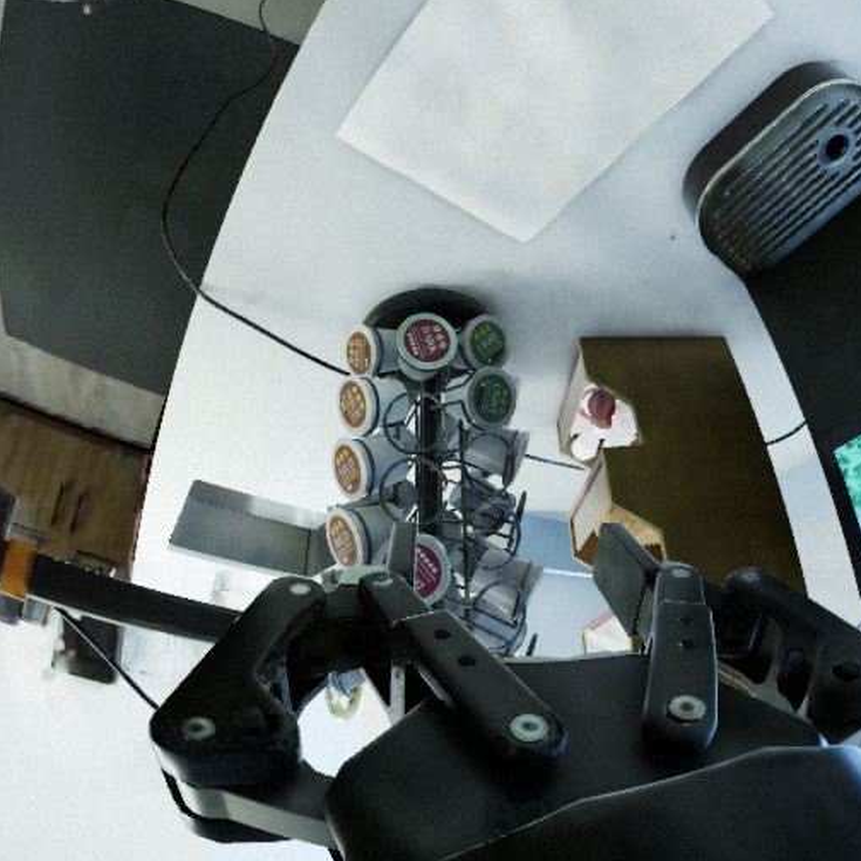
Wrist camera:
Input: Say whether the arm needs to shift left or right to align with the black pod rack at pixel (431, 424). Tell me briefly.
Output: Left!
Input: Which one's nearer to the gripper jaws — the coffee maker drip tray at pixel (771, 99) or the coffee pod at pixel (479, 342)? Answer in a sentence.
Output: The coffee pod is the closer one.
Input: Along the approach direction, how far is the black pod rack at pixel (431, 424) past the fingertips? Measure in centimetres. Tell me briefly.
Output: Still 29.9 centimetres.
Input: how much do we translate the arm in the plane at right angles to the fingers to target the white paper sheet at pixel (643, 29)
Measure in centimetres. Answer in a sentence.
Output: Correction is 11.9 centimetres right and 27.1 centimetres up.
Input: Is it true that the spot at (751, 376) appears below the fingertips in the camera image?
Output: No.
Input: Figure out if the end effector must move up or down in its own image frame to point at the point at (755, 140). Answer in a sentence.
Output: Shift up, then it points at the point at (755, 140).
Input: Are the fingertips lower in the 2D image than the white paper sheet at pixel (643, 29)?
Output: Yes.
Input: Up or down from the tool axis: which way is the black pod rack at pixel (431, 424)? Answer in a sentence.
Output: To aim directly at the black pod rack at pixel (431, 424), the end effector must shift, in its own frame, down.
